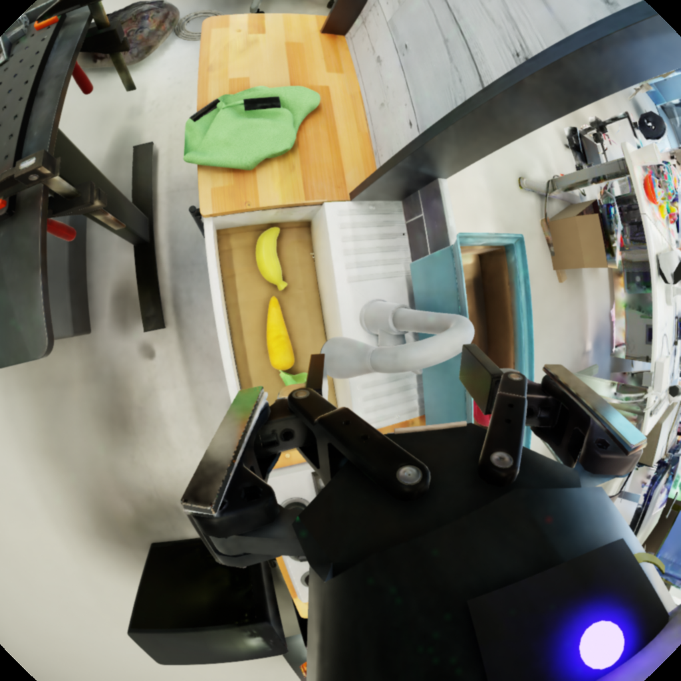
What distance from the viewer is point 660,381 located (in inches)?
29.34

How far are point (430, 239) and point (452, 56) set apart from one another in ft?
0.741

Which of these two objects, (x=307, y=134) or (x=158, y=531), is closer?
(x=307, y=134)

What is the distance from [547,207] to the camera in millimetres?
1274

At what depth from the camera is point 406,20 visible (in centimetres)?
23.6

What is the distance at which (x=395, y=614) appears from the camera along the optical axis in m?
0.030

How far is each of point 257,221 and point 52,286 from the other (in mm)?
714

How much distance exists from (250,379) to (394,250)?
284mm

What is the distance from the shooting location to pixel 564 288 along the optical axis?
4.427ft

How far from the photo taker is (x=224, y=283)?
0.440 m

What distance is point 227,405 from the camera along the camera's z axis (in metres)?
0.924

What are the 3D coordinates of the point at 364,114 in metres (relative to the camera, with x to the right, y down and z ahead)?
(0.036, -0.341, 0.389)

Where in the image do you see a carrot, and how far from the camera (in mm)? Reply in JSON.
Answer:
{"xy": [286, 361], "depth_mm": 440}

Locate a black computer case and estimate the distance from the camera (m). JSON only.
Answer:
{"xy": [194, 618], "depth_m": 0.553}

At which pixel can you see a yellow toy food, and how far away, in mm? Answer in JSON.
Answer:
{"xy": [271, 273], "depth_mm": 438}

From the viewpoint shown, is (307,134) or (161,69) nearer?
(307,134)

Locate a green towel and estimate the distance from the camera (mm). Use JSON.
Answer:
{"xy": [249, 139], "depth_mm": 331}

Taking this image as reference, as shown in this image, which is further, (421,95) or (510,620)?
(421,95)

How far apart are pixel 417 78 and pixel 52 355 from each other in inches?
46.74

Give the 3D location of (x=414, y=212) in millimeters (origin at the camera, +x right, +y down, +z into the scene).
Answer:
(101, -174, 395)

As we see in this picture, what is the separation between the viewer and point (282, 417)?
0.113m

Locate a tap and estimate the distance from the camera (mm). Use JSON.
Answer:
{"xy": [451, 340], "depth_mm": 209}
